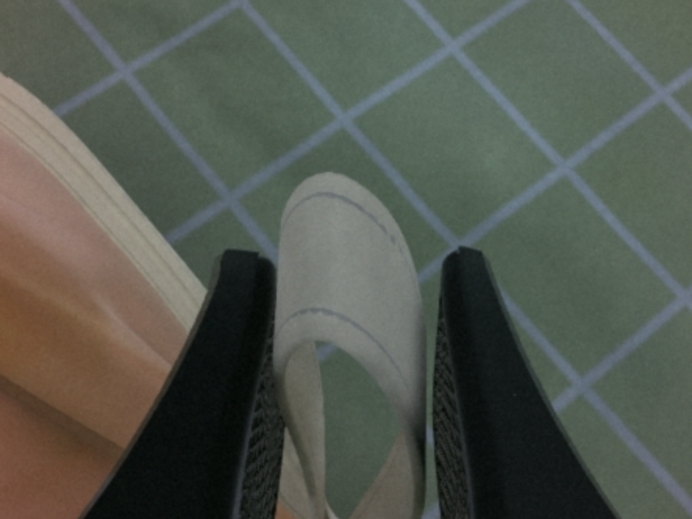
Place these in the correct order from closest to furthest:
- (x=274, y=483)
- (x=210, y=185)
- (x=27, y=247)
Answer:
(x=274, y=483), (x=27, y=247), (x=210, y=185)

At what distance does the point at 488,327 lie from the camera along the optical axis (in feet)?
0.386

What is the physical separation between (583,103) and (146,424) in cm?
24.7

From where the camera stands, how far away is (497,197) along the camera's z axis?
31.7 cm

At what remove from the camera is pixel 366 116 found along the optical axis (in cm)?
32.3

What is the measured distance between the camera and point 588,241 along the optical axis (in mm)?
315

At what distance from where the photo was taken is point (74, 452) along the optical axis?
0.882 feet

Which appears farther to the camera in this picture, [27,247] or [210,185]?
[210,185]

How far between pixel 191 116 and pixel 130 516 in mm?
229

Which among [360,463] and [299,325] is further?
[360,463]

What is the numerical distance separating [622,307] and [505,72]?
76 mm

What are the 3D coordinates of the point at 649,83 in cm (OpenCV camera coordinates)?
(8.8, -5.1, 33.5)

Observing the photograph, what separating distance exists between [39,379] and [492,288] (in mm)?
167

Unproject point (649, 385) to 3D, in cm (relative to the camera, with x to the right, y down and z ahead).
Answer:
(7.9, 3.3, 30.1)

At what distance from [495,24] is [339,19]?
0.150ft

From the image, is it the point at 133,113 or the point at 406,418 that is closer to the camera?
the point at 406,418

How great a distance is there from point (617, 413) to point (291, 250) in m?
0.202

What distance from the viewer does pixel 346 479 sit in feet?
0.932

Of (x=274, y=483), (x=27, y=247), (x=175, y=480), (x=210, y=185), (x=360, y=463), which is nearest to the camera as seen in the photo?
(x=175, y=480)

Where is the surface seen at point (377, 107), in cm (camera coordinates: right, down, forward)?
(0.9, -4.2, 32.4)

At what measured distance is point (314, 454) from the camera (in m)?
0.143

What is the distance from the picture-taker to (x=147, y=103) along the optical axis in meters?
0.318

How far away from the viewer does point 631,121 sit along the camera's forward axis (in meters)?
0.330
